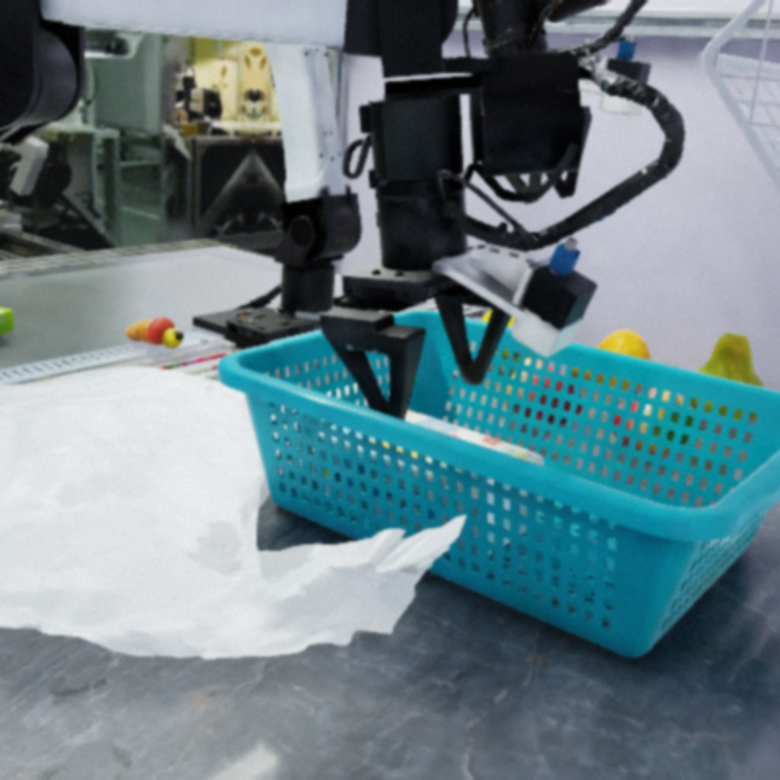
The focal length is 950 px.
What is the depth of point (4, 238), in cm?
163.1
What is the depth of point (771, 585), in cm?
61.8
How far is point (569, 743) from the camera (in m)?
0.45
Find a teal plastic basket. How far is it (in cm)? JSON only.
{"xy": [654, 550], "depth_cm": 47.9}
